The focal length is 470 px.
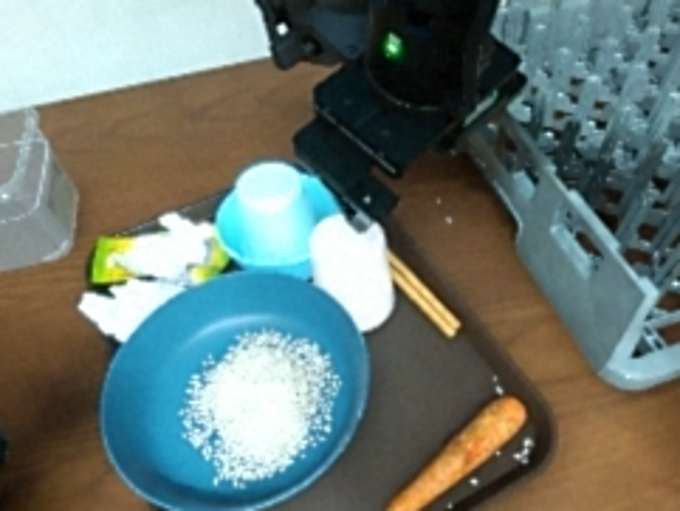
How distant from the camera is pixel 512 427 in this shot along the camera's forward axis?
1.074ft

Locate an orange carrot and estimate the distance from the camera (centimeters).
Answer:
[512,413], 33.0 centimeters

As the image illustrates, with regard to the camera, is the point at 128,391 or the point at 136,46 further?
the point at 136,46

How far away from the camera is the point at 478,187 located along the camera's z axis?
0.537 m

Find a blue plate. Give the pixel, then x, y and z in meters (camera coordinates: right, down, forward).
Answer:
(241,303), at (-0.088, 0.051, 0.432)

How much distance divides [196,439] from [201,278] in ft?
0.465

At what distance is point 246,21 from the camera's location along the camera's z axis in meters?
0.717

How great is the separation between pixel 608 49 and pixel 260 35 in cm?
45.1

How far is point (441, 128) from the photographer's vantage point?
0.252 meters

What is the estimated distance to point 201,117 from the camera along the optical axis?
671 mm

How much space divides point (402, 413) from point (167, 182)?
1.297ft

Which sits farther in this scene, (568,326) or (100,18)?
(100,18)

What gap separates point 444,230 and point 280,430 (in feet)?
0.872

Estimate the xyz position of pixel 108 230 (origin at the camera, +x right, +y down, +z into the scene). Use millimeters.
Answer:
(-252, -17, 546)

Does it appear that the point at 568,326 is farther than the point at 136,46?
No

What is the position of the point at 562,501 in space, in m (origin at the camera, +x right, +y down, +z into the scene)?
(0.165, 0.184, 0.313)

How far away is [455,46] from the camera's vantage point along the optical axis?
8.64 inches

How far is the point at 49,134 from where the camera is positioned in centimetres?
67.5

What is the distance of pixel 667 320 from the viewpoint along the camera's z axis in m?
0.392
